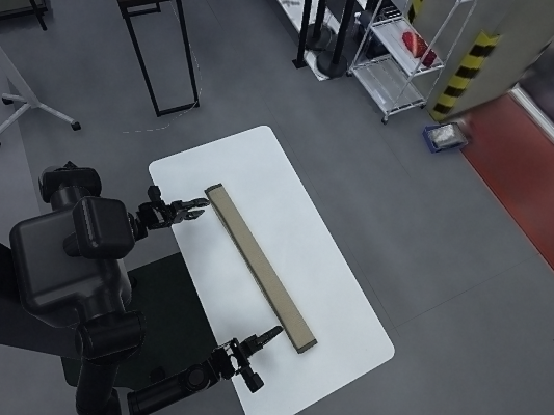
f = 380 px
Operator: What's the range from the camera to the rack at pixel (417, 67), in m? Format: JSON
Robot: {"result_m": 2.48}
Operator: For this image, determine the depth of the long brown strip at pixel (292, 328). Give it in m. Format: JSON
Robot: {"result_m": 1.46}
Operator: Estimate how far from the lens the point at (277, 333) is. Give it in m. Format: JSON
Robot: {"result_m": 1.32}
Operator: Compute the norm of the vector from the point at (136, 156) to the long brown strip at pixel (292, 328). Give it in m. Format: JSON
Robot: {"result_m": 1.80}
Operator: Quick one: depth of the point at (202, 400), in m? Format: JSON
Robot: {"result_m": 2.04}
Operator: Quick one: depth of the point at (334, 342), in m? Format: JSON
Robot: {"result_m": 1.45}
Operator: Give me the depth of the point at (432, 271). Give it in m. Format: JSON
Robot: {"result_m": 2.44}
